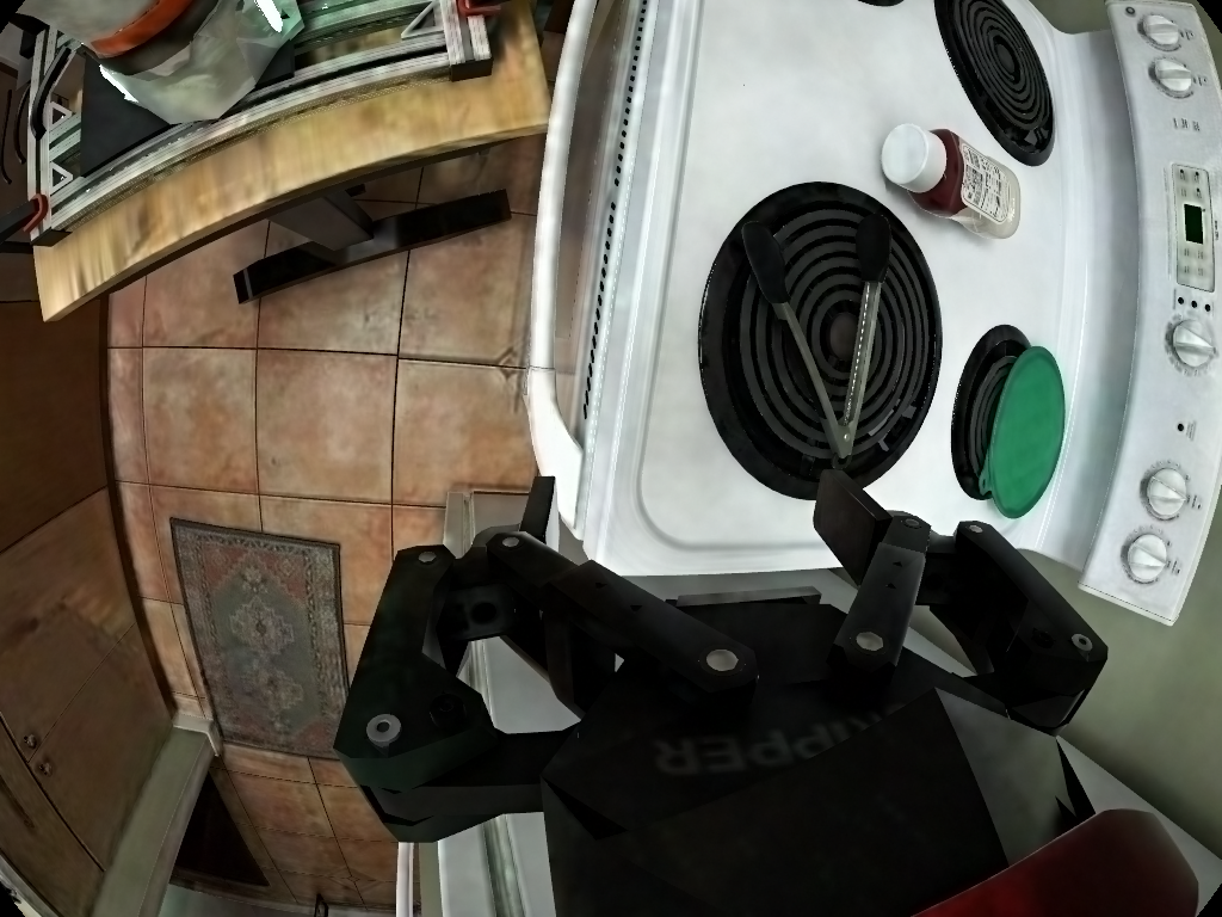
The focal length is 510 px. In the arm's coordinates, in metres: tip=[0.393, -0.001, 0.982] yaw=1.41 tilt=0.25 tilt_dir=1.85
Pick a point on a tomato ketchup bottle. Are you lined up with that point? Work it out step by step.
Tomato ketchup bottle: at (980, 203)
Going straight down, the gripper lands at: (501, 343)
Error right in the picture ~ 0.319 m
Error up in the picture ~ 0.169 m
Picture right, in the arm's axes = (cos(yaw), sin(yaw)) = (cos(1.41), sin(1.41)) = (0.160, 0.987)
Picture up, in the arm's axes = (-sin(yaw), cos(yaw)) = (-0.987, 0.160)
Move = error right * picture right + error up * picture up = 0.319 * (0.160, 0.987) + 0.169 * (-0.987, 0.160) = (-0.116, 0.342) m
New position = tip + move = (0.393, -0.001) + (-0.116, 0.342) = (0.277, 0.341) m
Distance to move = sqrt((-0.116)**2 + 0.342**2) = 0.361 m
Lined up (within 0.02 m)? 0.361 >= 0.02, so no
